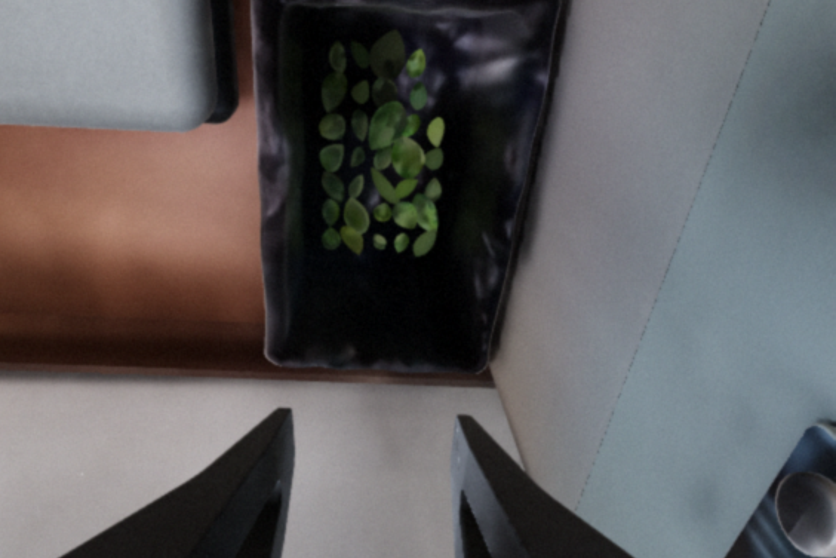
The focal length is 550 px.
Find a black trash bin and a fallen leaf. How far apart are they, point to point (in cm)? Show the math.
Black trash bin: pixel (472, 248), depth ≈ 51.1 cm
Fallen leaf: pixel (393, 58), depth ≈ 50.4 cm
Gap across the image ≈ 18.6 cm
Depth gap = 51.1 - 50.4 = 0.7 cm
Total distance = √(gap across the image² + depth gap²) = √(18.6² + 0.7²) = 18.6 cm
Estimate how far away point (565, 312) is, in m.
0.365
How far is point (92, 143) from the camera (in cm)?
72.6
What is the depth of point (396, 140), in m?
0.539
